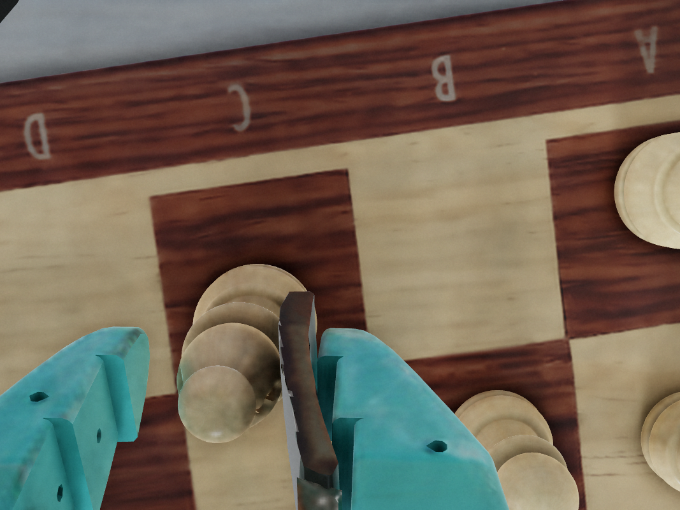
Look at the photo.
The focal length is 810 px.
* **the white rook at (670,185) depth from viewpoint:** 11.0 centimetres
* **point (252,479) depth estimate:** 12.7 centimetres
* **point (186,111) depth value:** 12.2 centimetres
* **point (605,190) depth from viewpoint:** 12.3 centimetres
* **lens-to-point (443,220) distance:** 12.4 centimetres
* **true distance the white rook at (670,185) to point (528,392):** 3.8 centimetres
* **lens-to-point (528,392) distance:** 12.6 centimetres
